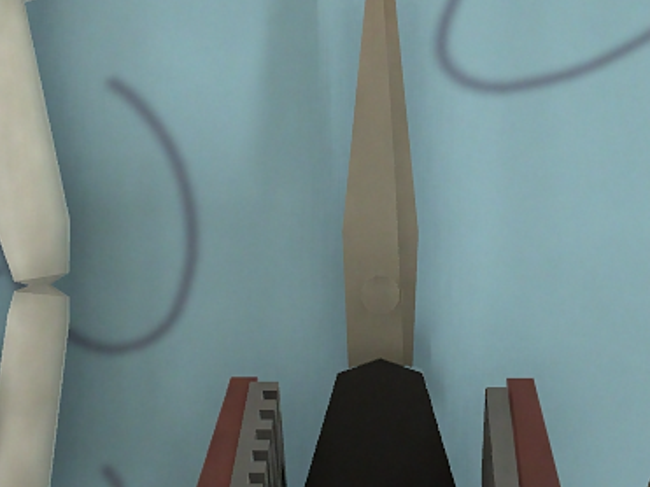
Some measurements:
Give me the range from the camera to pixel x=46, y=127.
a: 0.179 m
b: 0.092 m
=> a: 0.179 m
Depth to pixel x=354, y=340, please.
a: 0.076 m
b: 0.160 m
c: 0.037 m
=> b: 0.160 m
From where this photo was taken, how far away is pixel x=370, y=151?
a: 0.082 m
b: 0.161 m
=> b: 0.161 m
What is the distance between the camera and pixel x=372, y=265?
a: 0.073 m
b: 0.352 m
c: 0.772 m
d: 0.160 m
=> d: 0.160 m
